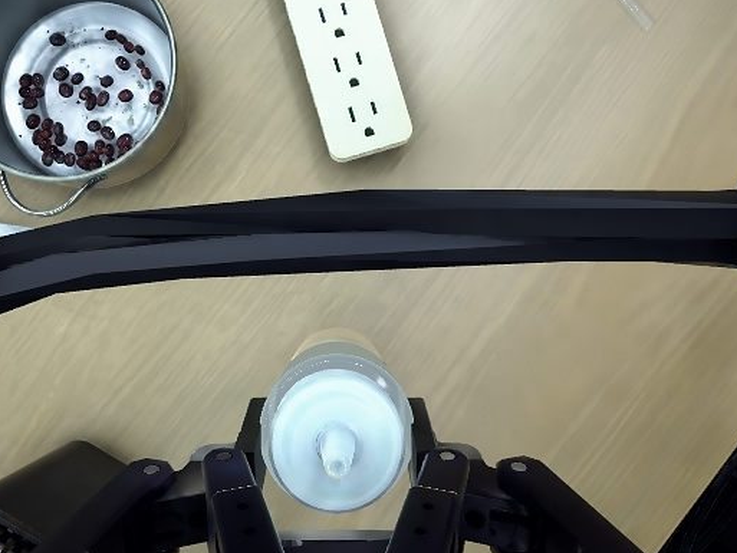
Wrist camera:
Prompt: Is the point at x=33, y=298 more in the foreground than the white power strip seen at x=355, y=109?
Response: yes

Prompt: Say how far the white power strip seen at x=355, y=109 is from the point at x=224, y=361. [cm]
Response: 16.3cm

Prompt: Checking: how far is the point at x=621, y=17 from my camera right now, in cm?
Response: 37.9cm

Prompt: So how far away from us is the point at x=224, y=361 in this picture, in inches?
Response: 14.2in

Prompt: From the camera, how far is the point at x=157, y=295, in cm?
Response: 35.9cm

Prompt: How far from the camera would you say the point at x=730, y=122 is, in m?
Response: 0.382m

